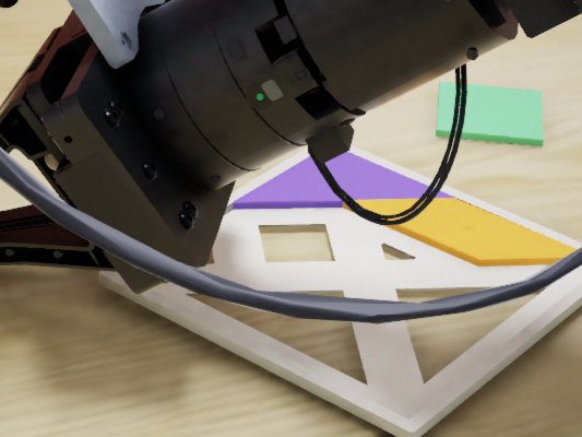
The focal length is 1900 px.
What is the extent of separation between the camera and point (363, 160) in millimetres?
695

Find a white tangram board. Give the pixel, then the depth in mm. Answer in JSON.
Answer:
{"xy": [389, 380], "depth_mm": 585}

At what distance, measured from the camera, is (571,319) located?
2.052ft

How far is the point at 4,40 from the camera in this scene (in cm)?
77.6

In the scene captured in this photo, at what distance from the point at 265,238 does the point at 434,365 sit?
8.9cm

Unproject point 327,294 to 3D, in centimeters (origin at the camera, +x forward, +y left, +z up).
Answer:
(63.0, -1.2, -2.5)

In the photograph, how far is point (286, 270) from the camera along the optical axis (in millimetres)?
635

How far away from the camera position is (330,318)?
0.424 m

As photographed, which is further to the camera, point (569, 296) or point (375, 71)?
point (569, 296)

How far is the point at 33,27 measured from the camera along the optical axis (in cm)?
78.8

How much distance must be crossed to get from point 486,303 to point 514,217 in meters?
0.241

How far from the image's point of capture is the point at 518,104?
74.6 centimetres

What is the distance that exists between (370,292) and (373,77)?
10.9 centimetres

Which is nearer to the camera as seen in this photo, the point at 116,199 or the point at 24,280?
the point at 116,199

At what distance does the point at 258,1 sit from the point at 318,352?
12.2cm

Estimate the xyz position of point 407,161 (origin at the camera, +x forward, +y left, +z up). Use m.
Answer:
(0.710, -0.044, 0.021)

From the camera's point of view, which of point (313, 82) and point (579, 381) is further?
point (579, 381)

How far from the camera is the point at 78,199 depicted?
1.782ft
